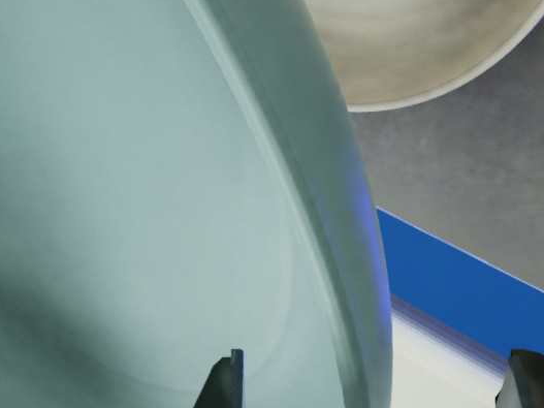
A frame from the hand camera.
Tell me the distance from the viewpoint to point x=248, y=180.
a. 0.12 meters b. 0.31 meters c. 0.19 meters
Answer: a
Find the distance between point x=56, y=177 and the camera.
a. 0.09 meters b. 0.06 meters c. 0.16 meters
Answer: c
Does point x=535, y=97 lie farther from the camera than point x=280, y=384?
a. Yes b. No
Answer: a
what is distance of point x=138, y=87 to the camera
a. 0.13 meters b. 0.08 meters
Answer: a
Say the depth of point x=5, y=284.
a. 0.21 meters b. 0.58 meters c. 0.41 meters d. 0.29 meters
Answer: a
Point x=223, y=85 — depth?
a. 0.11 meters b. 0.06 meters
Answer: a
